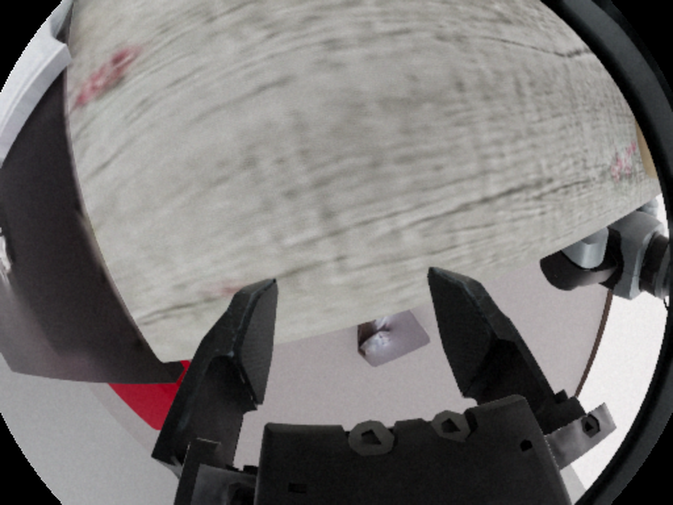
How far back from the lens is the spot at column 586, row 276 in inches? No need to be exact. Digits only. 9
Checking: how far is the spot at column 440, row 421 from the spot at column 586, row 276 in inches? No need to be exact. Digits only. 15
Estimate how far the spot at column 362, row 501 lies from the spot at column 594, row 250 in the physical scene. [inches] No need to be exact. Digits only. 15
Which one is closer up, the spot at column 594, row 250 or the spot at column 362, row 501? spot at column 362, row 501
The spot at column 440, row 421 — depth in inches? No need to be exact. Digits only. 1
